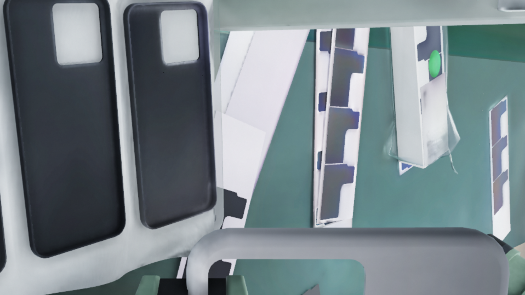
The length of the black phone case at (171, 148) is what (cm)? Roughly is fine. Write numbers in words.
Seventeen centimetres.
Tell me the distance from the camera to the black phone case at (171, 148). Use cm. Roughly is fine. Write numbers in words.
Fifty-six centimetres.
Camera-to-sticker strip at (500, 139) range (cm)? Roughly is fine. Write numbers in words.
One hundred twenty-three centimetres.
